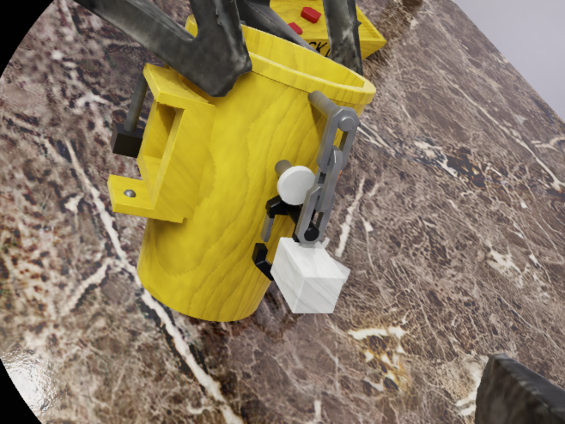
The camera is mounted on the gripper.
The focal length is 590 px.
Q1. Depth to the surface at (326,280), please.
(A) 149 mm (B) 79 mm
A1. A

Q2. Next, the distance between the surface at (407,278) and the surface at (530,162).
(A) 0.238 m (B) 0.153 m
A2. A

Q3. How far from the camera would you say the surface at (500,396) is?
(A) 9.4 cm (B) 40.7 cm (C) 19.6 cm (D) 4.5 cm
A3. A

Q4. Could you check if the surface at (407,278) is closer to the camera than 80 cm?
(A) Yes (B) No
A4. A

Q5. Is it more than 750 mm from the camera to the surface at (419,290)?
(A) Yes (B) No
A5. B

